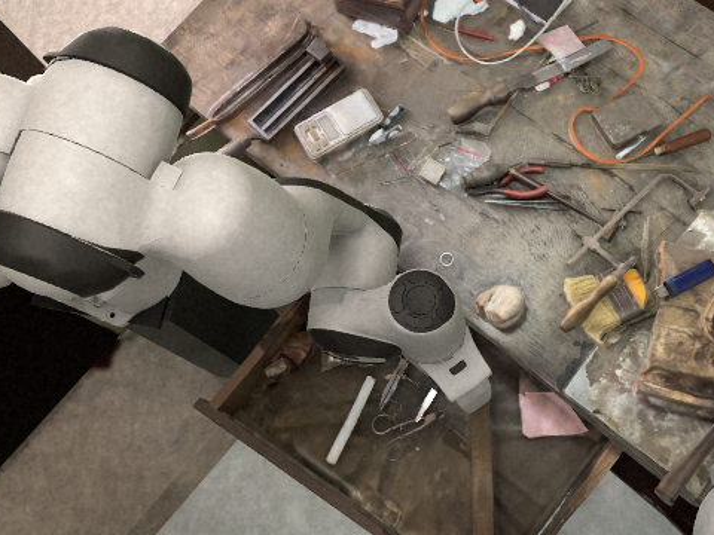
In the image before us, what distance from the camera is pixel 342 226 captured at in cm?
92.5

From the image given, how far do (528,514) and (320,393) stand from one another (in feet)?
1.158

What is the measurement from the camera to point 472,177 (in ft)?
4.033

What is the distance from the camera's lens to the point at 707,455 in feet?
3.537

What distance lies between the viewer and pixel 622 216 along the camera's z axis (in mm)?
1197

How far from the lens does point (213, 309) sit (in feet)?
4.682

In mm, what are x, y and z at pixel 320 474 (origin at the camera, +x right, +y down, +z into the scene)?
(-54, 310, 1285)

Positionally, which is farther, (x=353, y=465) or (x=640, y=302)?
(x=353, y=465)

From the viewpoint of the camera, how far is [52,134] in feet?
2.093

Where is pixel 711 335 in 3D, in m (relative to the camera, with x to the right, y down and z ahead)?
(0.453, 0.086, 1.082)

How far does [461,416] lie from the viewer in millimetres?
1264

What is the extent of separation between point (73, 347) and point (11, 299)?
294 millimetres

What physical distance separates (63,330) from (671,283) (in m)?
1.171

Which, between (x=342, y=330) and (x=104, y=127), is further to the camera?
(x=342, y=330)

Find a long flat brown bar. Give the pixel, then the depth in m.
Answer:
[481,514], 1.180 m

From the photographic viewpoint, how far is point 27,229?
0.626 meters

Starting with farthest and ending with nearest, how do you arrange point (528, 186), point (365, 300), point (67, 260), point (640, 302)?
1. point (528, 186)
2. point (640, 302)
3. point (365, 300)
4. point (67, 260)

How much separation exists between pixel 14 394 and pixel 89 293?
46.94 inches
